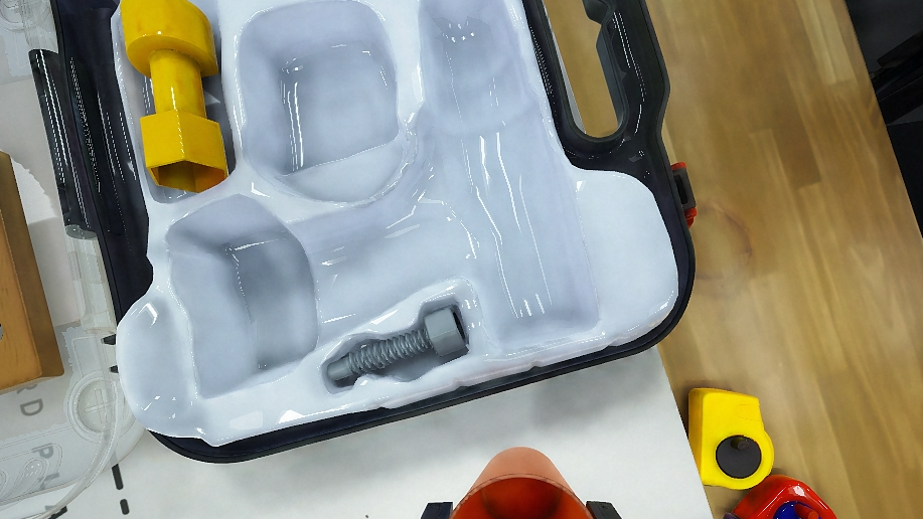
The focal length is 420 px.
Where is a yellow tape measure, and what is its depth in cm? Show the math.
Location: (740, 458)
Endpoints: (731, 391), (731, 488)
Size in pixels = 488 − 391 = 97 px
Real size ≈ 6.6 cm
Depth = focal length × real size / size in pixels = 420 × 6.6 / 97 = 28.6 cm
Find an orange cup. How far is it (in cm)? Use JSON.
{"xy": [505, 517], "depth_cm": 15.6}
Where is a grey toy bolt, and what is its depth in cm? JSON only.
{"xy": [442, 339], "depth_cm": 15.2}
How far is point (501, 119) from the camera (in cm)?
19.3
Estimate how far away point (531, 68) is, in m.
0.172
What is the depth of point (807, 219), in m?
0.332
